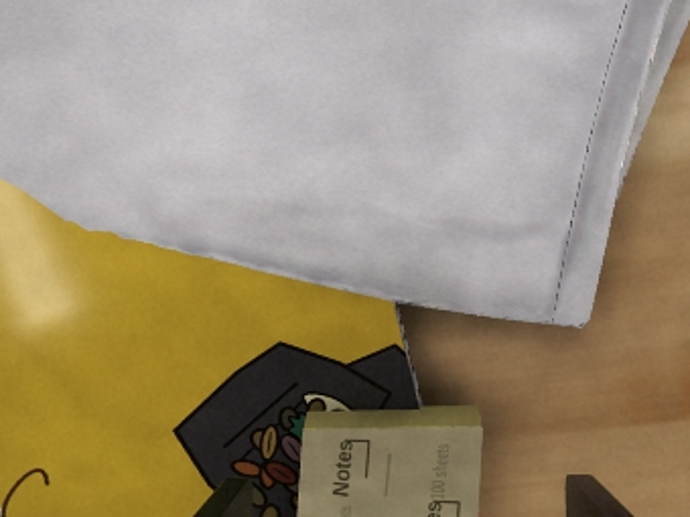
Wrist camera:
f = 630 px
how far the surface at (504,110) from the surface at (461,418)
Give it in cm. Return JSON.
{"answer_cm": 8}
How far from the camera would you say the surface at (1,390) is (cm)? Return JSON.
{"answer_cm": 18}
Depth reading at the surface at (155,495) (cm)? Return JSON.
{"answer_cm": 19}
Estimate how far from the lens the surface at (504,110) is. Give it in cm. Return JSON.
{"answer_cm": 15}
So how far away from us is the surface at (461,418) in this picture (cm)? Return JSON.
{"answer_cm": 17}
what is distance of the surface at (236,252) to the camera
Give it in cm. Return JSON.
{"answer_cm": 16}
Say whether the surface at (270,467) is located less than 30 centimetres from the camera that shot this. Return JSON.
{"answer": true}
